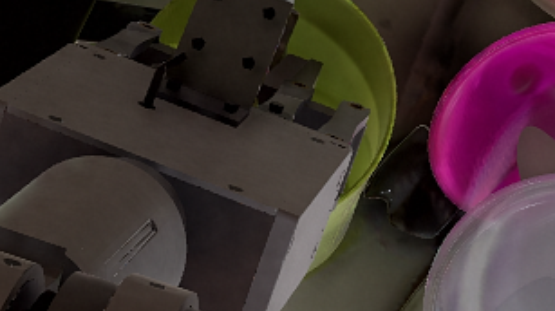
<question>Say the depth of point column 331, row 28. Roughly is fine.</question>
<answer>0.92 m</answer>
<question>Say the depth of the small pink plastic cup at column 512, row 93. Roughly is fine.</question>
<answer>1.02 m</answer>
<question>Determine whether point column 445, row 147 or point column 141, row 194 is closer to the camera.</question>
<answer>Point column 141, row 194</answer>
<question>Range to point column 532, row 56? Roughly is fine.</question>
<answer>1.01 m</answer>
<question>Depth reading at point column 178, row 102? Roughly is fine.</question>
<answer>0.76 m</answer>
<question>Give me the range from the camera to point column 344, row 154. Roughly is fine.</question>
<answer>0.77 m</answer>
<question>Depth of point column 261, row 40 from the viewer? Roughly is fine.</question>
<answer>0.77 m</answer>
